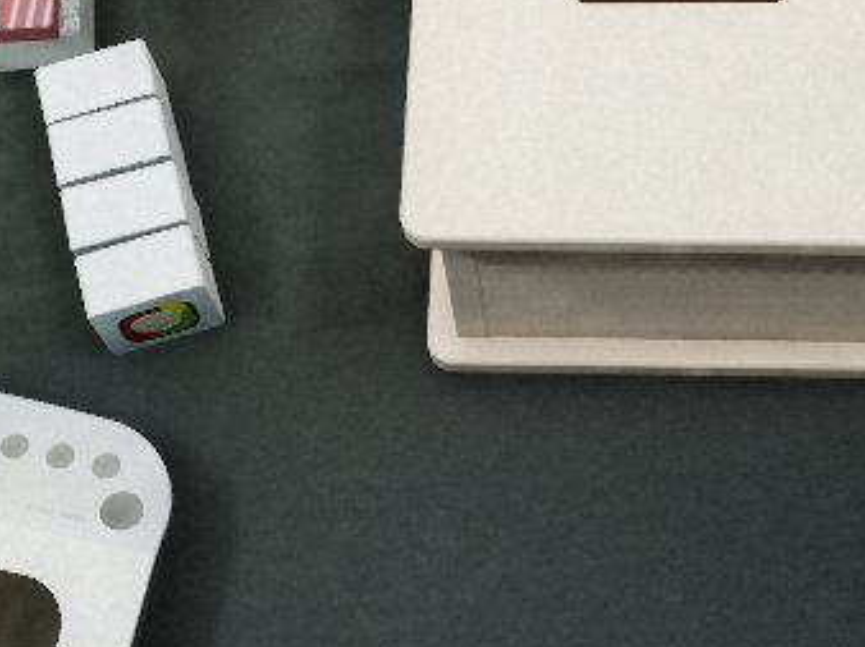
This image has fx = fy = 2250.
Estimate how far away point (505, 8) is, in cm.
63.1
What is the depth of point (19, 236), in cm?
74.4
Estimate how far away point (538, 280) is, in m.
0.65
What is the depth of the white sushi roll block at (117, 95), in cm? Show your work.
True size: about 4.0 cm
Edges: (43, 114), (163, 84)
Apparent size = sqrt((163 - 43)^2 + (114 - 84)^2) = 124 px
Depth = focal length * true size / apparent size = 2250 * 4.0 / 124 = 72.6 cm
